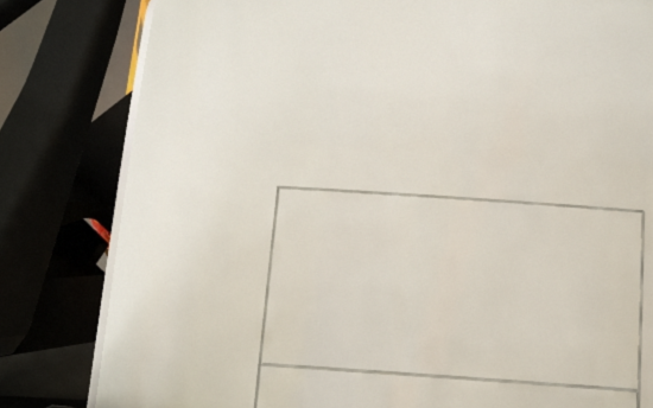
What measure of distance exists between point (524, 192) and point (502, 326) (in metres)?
0.015

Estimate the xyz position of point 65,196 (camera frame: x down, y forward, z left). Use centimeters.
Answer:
(-0.1, 19.4, 4.7)

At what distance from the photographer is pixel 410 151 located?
0.385 ft

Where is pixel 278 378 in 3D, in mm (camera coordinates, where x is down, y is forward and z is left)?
(19, 113, 5)

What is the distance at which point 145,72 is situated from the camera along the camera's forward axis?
4.99 inches

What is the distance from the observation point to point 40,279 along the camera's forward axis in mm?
195

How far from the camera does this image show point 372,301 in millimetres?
113

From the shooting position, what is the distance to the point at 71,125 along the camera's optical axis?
189 millimetres

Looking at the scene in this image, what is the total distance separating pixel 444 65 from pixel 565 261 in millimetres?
27

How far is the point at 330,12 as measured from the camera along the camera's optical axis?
124mm

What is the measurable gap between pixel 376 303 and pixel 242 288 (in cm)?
1.5

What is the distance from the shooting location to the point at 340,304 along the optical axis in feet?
0.373

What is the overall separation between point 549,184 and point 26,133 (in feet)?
0.348

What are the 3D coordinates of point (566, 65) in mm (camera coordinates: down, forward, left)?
(-16, 119, -28)

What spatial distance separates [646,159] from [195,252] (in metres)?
0.052

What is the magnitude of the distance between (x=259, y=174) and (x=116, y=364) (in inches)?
1.04

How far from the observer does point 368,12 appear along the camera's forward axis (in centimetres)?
12.4

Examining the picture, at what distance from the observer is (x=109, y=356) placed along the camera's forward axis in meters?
0.118
